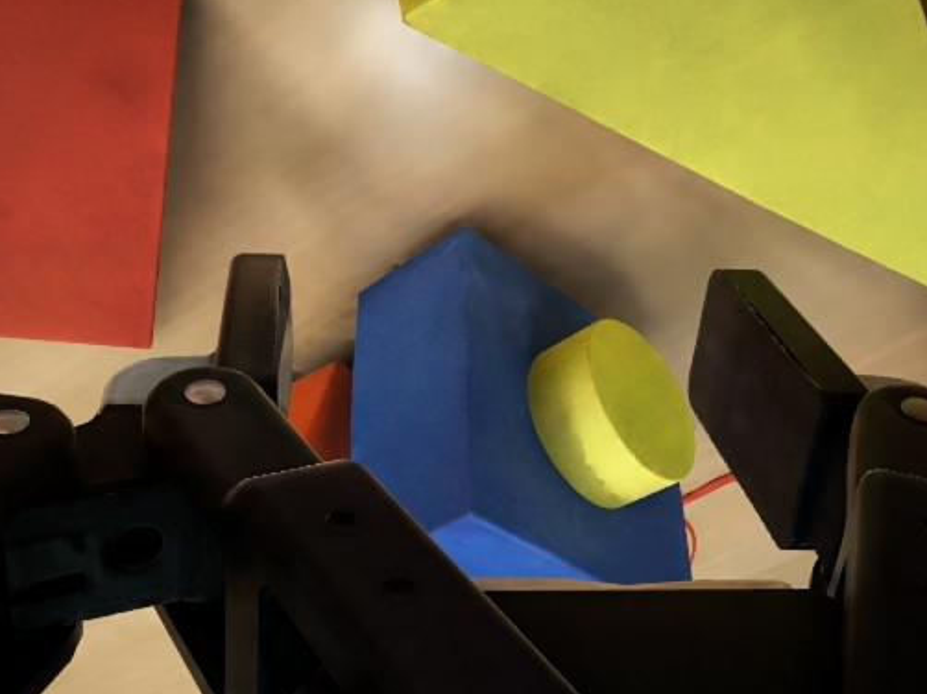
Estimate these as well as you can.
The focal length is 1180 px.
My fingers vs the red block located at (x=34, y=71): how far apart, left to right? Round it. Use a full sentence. The TCP must translate sideways to align with the red block located at (x=34, y=71), by 8 centimeters left.
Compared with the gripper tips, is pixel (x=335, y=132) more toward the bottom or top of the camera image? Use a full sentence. Pixel (x=335, y=132) is nearer the top of the camera image than the gripper tips.
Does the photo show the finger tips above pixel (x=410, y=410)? Yes.
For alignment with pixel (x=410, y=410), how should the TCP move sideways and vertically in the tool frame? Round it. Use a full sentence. The gripper is lined up with pixel (x=410, y=410) once it moves 0 centimeters left and 5 centimeters down.
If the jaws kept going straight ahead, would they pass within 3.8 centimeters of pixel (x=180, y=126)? No.
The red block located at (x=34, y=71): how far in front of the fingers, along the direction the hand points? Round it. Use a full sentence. Ignoring sideways offset, the red block located at (x=34, y=71) is ahead of the fingertips along the gripper's pointing direction by 7 centimeters.
